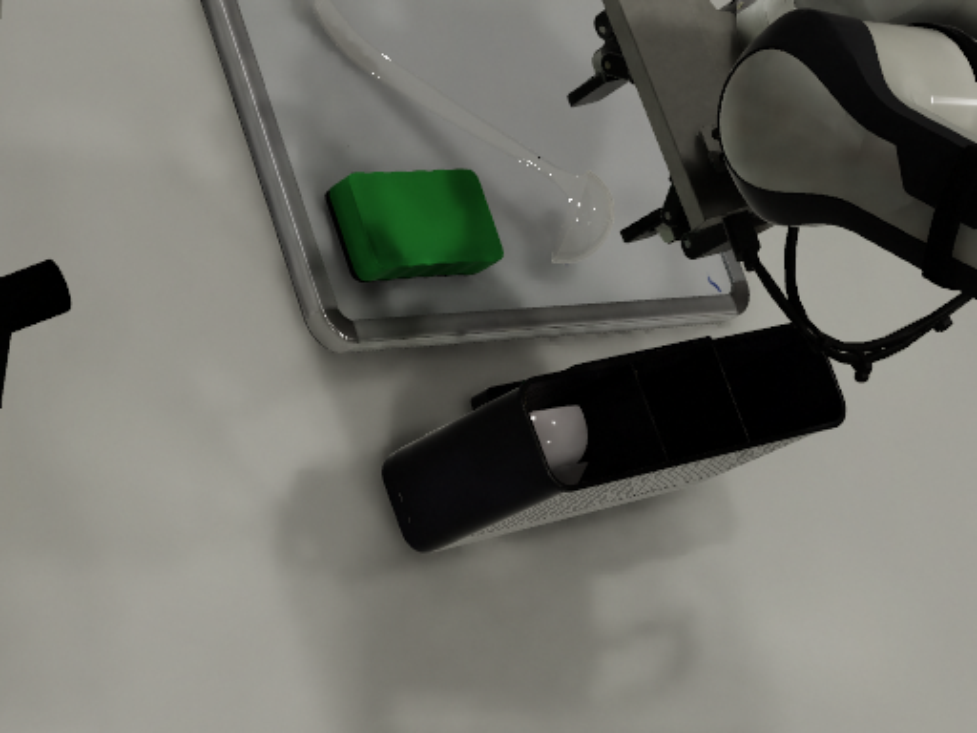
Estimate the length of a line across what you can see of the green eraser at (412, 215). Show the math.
Physical size: about 5.8 cm
Opposite edges: (410, 171), (417, 276)
Size in the image = sqrt((417 - 410)^2 + (276 - 171)^2) = 105 px
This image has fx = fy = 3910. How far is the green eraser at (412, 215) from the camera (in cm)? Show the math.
Distance = focal length * physical size / size in the image = 3910 * 5.8 / 105 = 216.0 cm
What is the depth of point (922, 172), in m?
1.717
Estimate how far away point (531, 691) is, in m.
2.077
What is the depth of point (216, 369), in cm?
200.6
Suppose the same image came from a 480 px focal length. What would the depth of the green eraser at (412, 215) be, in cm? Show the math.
Distance = focal length * physical size / size in the image = 480 * 5.8 / 105 = 26.5 cm
